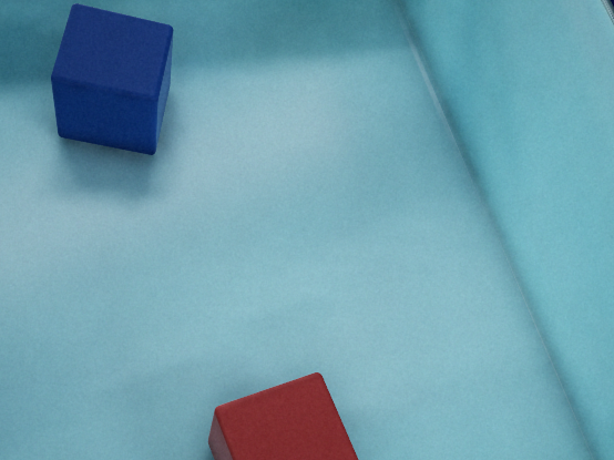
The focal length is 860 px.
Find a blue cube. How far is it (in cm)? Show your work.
Position in the image: (114, 61)
Edges: (97, 144), (125, 14)
Size in the image = sqrt((125 - 97)**2 + (144 - 14)**2) = 133 px
True size ~ 4.6 cm
Depth = focal length * true size / size in the image = 860 * 4.6 / 133 = 29.7 cm
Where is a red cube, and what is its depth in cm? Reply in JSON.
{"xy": [287, 428], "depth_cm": 25.1}
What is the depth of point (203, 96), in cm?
33.3
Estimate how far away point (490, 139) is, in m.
0.338
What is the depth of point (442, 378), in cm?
31.0
